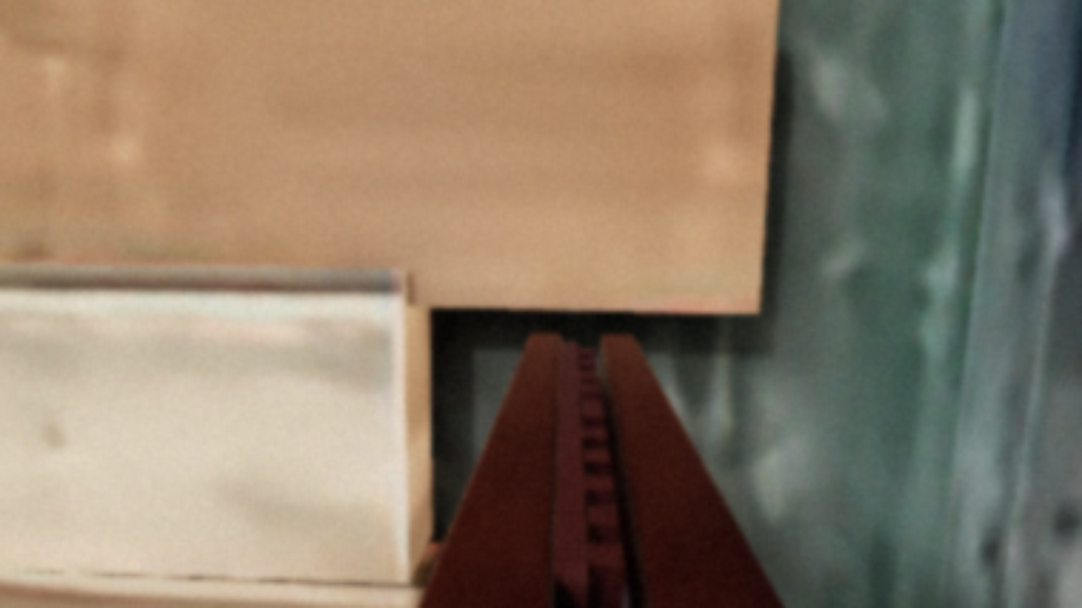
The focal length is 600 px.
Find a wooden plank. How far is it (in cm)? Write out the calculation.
Position in the image: (155, 395)
Edge pixels: (27, 570), (31, 266)
Size in pixels = √((31 - 27)² + (570 - 266)²) = 304 px
Real size ≈ 5.5 cm
Distance = focal length × real size / size in pixels = 600 × 5.5 / 304 = 10.9 cm
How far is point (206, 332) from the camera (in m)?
0.101
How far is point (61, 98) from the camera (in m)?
0.099
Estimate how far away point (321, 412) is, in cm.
10.1
